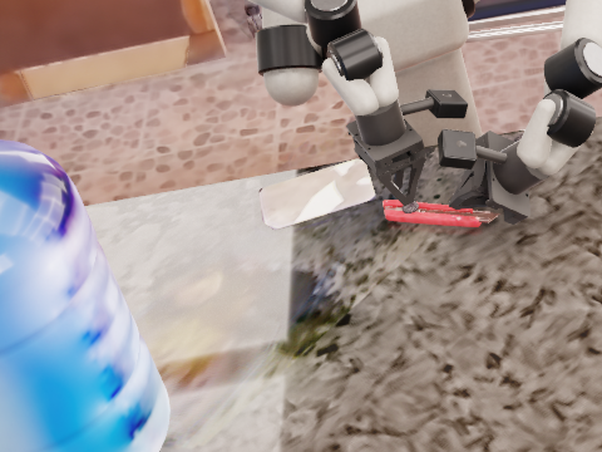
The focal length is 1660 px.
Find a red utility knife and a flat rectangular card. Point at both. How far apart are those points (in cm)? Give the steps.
Red utility knife: pixel (424, 216), depth ≈ 210.8 cm
Flat rectangular card: pixel (329, 182), depth ≈ 223.2 cm
Difference across the image ≈ 13.5 cm
Depth difference = 223.2 − 210.8 = 12.4 cm
Straight-line distance = √(difference across the image² + depth difference²) = √(13.5² + 12.4²) = 18.3 cm
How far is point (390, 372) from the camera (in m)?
1.915
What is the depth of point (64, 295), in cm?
169.4
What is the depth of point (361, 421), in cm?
186.4
